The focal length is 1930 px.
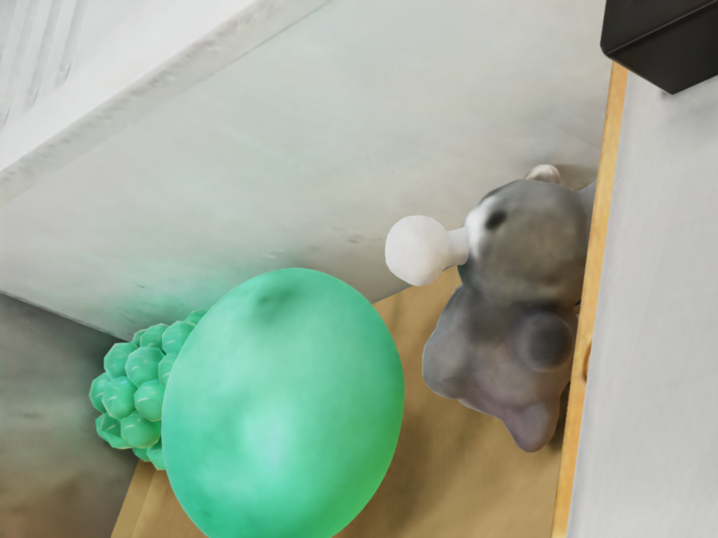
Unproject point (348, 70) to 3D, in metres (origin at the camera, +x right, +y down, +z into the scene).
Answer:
(-0.002, -0.042, 0.410)

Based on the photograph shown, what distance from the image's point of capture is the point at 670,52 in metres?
0.22

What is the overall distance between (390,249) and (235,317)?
1.89 inches

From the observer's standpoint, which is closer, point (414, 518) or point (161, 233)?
point (414, 518)

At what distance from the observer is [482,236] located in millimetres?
396

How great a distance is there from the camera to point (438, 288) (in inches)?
19.58

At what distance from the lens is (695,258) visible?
21.6 centimetres

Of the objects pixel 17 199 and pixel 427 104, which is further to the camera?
pixel 17 199

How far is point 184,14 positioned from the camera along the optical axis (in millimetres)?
419

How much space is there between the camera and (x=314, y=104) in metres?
0.43

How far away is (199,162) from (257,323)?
0.191ft

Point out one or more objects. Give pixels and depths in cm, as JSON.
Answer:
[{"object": "green rounded toy", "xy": [254, 424], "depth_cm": 41.8}, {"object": "grey plush toy", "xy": [510, 245], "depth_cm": 39.3}]

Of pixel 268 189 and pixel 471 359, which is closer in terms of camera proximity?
pixel 471 359

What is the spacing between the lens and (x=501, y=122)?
1.377 ft

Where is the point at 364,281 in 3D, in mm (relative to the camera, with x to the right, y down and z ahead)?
(1, 3, 517)

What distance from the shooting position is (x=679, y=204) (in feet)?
0.73

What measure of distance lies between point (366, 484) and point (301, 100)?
88mm

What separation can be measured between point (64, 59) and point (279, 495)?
0.13m
